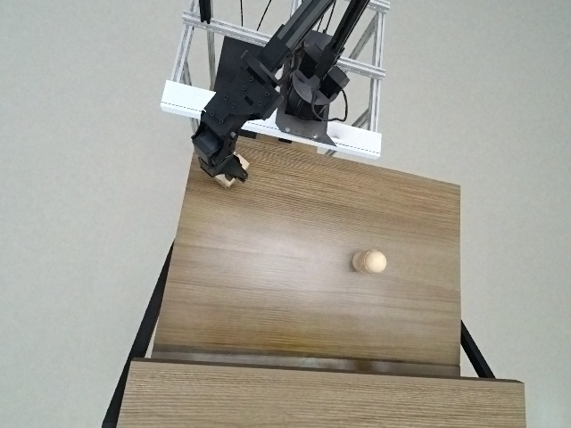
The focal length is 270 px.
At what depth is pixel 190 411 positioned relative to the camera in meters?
0.36

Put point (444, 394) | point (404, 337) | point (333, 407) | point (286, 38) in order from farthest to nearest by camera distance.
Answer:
point (404, 337), point (444, 394), point (333, 407), point (286, 38)

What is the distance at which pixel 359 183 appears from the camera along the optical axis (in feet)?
2.03

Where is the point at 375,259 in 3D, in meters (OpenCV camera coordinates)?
(0.168, 0.084, 0.513)

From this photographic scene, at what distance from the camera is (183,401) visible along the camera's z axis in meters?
0.36

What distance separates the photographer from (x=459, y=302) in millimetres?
623

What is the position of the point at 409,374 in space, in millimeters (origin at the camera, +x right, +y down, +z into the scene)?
(199, 257, 438)

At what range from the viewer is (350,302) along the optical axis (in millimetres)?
567

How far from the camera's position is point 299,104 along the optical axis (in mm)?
567

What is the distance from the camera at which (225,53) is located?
87.0 centimetres

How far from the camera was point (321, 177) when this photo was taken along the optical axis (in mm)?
600

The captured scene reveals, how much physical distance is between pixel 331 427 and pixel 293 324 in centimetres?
17.6

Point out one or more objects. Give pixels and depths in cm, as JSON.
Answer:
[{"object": "wooden egg cup", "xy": [361, 263], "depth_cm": 53.4}]

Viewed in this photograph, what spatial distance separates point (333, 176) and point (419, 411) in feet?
1.45

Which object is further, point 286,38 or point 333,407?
point 333,407

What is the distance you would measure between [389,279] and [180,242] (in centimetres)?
43.8

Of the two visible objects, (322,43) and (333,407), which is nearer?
(333,407)

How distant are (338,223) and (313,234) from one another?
62mm
